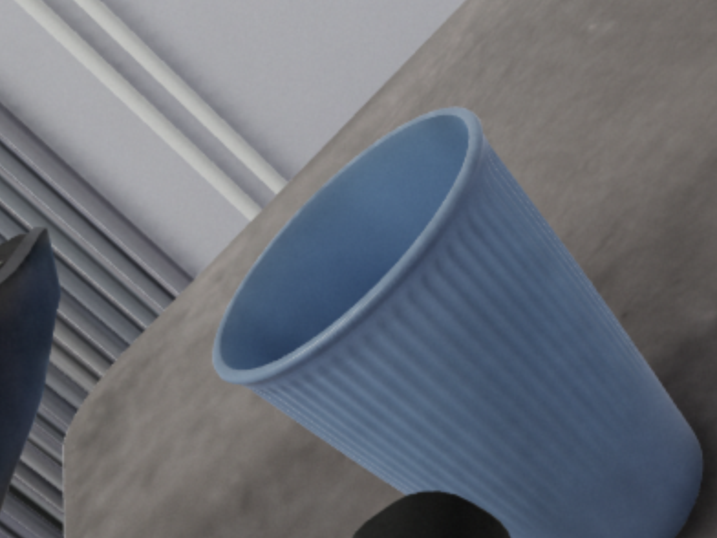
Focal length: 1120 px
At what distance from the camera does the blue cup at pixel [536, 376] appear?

240 mm

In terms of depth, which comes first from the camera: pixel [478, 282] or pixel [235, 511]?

Pixel [478, 282]

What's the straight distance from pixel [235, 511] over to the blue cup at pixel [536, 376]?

248 mm

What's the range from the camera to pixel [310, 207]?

295 mm

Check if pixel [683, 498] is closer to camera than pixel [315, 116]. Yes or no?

Yes

